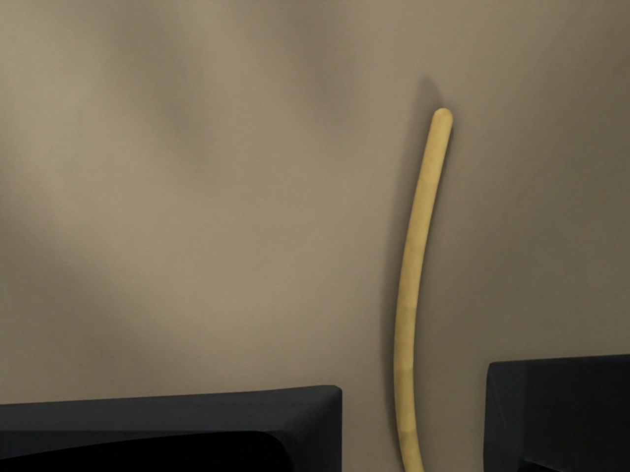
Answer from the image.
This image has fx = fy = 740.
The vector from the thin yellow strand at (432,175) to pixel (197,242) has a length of 3.5 cm.
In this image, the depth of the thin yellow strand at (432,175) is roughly 10.4 cm.
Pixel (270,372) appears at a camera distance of 11.3 cm.
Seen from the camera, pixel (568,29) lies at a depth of 10.4 cm.
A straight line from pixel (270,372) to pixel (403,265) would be 2.6 cm long.
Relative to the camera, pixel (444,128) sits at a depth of 10.3 cm.
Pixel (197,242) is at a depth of 10.9 cm.
